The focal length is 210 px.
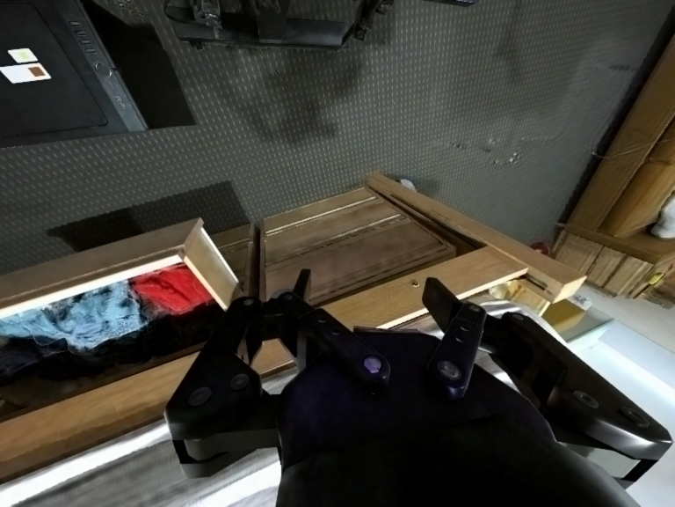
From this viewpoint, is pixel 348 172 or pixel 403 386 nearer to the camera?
pixel 403 386

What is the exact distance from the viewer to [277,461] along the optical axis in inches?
11.30

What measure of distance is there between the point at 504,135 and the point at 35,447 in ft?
7.351

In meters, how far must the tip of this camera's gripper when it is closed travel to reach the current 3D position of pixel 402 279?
0.392

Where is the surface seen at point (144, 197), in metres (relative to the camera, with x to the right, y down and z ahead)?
(-0.910, -0.263, 0.968)

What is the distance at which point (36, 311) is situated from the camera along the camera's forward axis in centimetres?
48.7

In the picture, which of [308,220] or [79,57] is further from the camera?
[308,220]

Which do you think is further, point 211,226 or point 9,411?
point 211,226

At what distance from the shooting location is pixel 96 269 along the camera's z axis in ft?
1.450

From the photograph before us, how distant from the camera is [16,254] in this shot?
3.078 ft

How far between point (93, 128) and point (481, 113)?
5.660 ft

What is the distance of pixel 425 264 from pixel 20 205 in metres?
1.633

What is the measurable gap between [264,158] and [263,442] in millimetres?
1157

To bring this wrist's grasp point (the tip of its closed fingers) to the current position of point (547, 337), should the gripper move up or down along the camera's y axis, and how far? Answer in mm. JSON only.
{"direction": "down", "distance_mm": 20}

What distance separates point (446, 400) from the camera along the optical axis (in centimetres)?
6.3

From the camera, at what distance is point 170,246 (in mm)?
463

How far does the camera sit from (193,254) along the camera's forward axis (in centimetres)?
50.6

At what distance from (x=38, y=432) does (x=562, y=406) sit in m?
0.760

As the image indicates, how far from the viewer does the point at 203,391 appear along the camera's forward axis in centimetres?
5.8

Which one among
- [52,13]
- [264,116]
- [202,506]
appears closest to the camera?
[202,506]

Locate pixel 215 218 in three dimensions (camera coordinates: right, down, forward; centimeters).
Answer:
(-65.9, -18.8, 111.1)

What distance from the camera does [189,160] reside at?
94.4 centimetres

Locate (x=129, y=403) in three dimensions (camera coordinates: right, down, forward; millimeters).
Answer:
(-401, 289, 396)

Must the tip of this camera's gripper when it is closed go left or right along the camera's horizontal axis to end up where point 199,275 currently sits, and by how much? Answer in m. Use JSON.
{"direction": "left", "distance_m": 0.365}

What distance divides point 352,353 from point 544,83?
6.716 ft

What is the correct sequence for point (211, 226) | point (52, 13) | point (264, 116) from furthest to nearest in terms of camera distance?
1. point (211, 226)
2. point (264, 116)
3. point (52, 13)

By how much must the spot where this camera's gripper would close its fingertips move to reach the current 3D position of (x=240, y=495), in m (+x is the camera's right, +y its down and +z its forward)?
(-0.159, 0.322, 0.120)
